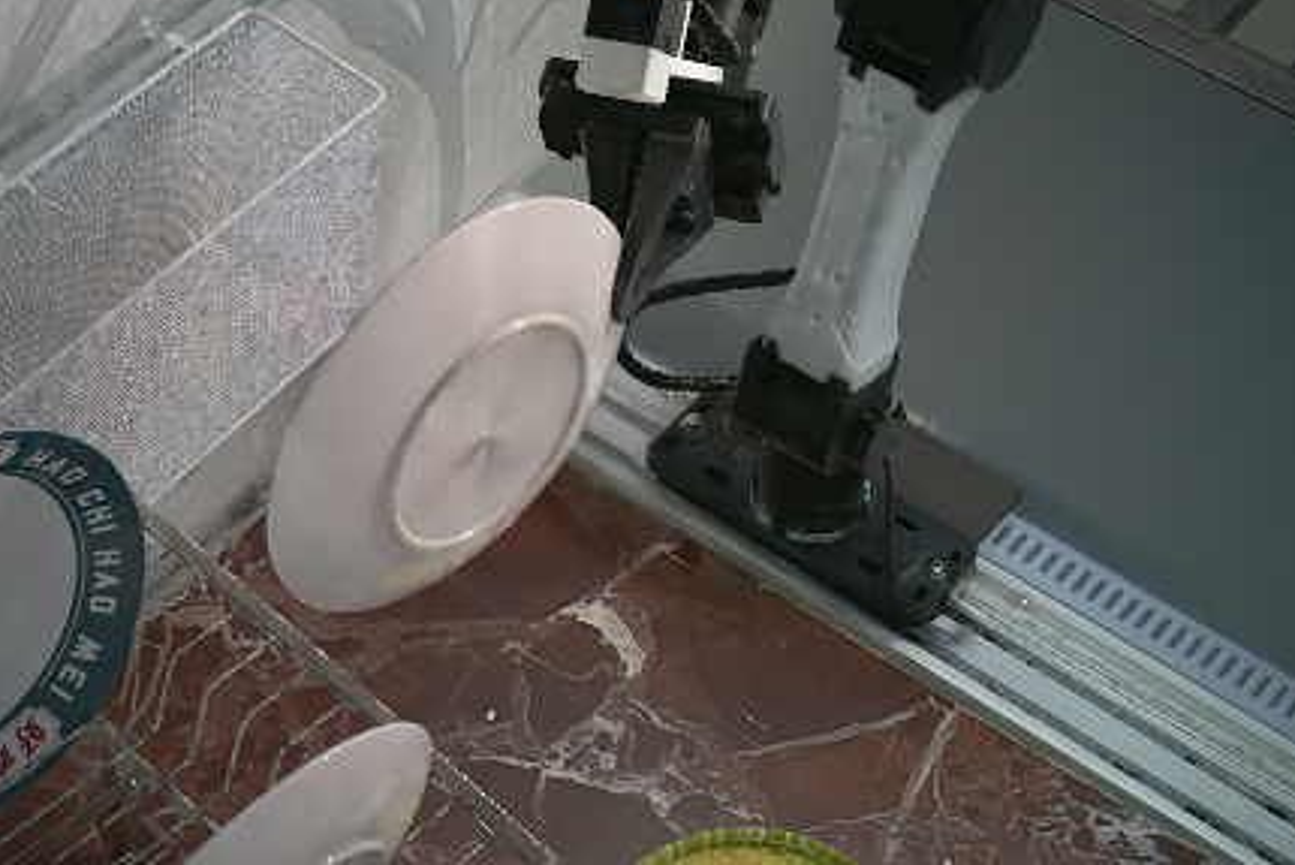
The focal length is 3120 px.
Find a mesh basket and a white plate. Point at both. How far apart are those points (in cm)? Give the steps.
Mesh basket: pixel (218, 429), depth ≈ 165.8 cm
White plate: pixel (377, 504), depth ≈ 124.9 cm
Offset across the image ≈ 9.3 cm
Depth offset = 165.8 - 124.9 = 40.9 cm
Total distance = √(offset across the image² + depth offset²) = √(9.3² + 40.9²) = 41.9 cm
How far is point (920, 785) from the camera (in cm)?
175.5
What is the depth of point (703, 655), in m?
1.815
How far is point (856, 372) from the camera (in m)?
1.724
